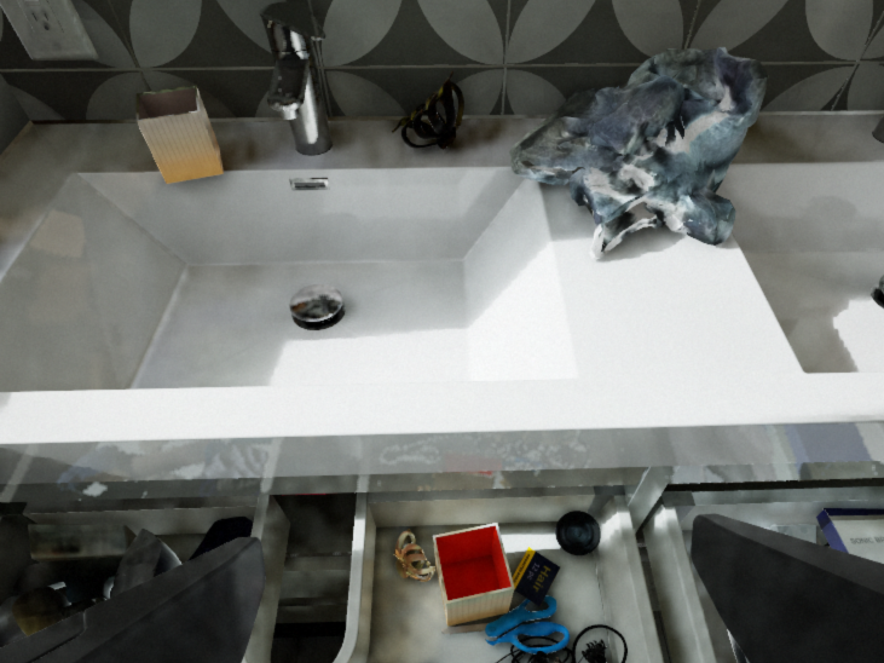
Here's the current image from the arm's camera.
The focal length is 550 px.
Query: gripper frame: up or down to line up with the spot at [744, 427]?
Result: Down.
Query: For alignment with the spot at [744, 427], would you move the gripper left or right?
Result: Right.
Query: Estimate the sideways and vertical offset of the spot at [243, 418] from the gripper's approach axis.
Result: 6.5 inches to the left, 2.4 inches down.
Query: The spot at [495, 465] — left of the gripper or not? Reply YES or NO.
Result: NO.
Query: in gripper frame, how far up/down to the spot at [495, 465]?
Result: 4.4 inches down.
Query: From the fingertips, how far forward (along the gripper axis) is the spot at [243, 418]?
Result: ~13.4 inches.
